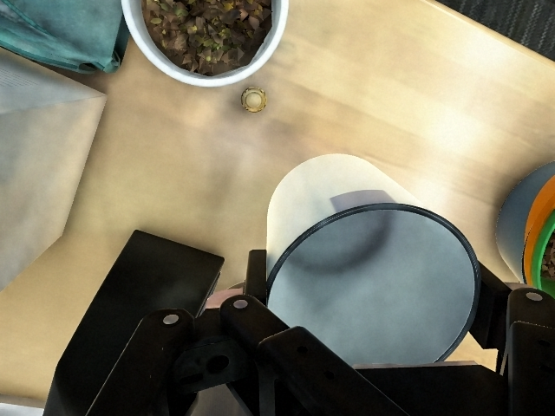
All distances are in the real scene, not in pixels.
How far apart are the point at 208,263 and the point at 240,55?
14.0 centimetres

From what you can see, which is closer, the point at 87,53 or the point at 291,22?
the point at 87,53

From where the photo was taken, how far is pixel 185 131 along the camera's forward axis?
0.878ft

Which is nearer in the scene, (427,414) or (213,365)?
(427,414)

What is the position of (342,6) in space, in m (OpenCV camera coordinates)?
(0.041, -0.127, 0.249)

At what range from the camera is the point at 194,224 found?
0.290m

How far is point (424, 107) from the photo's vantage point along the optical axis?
273 millimetres

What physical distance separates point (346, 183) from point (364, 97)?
0.464 feet

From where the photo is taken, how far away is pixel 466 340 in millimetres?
339

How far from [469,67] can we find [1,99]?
267 mm

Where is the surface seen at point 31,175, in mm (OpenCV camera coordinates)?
(-118, -16, 190)

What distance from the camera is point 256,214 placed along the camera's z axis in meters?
0.290

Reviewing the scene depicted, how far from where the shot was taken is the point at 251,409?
0.341 feet

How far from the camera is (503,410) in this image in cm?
7.8

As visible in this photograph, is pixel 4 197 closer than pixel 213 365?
No

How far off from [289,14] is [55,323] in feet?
0.934

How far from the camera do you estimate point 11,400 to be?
323 mm

